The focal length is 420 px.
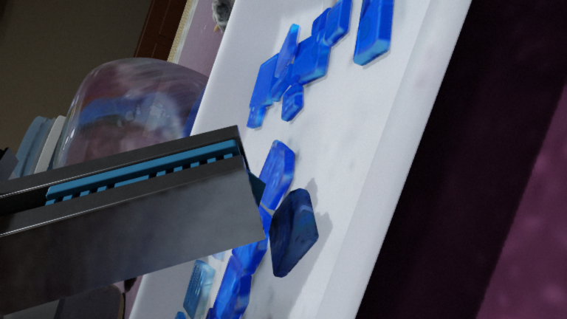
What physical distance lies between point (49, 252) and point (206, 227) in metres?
0.034

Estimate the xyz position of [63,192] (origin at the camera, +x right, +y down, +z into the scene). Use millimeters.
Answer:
(-52, 8, 98)

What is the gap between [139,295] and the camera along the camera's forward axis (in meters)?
0.200

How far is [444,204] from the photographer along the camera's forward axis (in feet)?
0.247

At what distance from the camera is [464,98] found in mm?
79

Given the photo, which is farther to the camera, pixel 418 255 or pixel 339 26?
pixel 339 26

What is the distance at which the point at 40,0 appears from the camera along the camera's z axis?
1.626 metres

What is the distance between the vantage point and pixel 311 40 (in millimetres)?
136

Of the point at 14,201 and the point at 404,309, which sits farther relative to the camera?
the point at 14,201

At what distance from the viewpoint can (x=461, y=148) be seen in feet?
0.248

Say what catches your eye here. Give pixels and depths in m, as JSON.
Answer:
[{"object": "blue tile", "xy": [322, 17], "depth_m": 0.134}]

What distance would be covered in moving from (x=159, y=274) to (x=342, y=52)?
135 mm

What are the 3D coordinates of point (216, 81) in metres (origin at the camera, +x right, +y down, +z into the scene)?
(-0.031, -0.036, 0.194)

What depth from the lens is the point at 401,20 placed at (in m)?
0.099

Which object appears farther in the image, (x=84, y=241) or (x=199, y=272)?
(x=199, y=272)

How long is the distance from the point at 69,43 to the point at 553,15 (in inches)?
75.06

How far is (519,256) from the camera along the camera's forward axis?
6.0 cm

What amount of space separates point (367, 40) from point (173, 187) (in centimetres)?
5.8
